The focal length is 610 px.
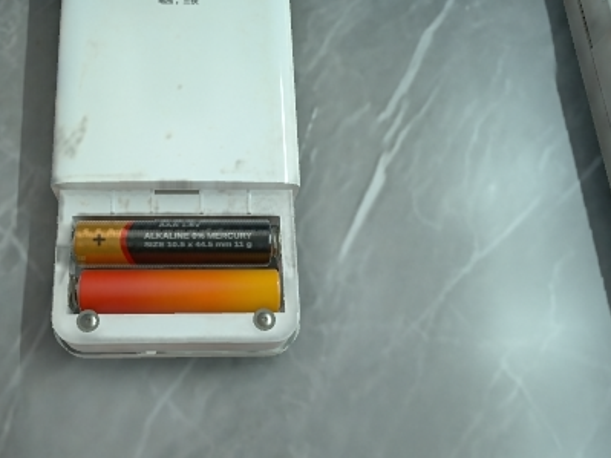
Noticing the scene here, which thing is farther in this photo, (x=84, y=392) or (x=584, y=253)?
(x=584, y=253)

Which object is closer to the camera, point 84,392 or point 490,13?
point 84,392

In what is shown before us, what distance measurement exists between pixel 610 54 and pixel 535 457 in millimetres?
104

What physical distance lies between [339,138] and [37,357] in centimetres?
9.3

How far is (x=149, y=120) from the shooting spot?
0.135 metres

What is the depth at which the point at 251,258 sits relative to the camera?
0.132 meters

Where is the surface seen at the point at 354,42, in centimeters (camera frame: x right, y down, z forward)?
(1.2, -5.0, 17.7)

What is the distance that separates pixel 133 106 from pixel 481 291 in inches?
3.66

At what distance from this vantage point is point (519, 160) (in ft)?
0.564

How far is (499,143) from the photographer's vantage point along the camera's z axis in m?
0.173

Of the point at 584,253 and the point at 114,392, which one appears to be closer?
the point at 114,392

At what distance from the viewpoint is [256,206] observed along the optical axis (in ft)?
0.449

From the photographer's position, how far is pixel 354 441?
0.134m

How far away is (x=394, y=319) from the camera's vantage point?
148 mm

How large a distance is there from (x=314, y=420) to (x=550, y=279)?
0.227ft

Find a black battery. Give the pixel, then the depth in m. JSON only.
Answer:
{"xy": [224, 244], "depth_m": 0.130}

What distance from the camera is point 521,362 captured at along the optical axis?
150mm

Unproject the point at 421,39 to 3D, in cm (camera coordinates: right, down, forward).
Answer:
(3.1, -5.1, 18.2)

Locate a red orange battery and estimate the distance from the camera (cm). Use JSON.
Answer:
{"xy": [251, 297], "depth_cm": 12.7}
